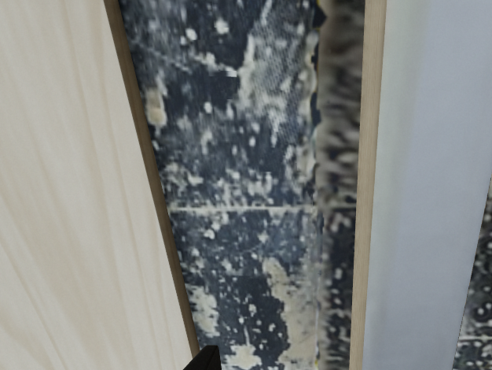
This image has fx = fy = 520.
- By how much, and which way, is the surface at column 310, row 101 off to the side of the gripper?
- Left 1.5 centimeters
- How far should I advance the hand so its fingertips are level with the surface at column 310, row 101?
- 16.5 centimeters
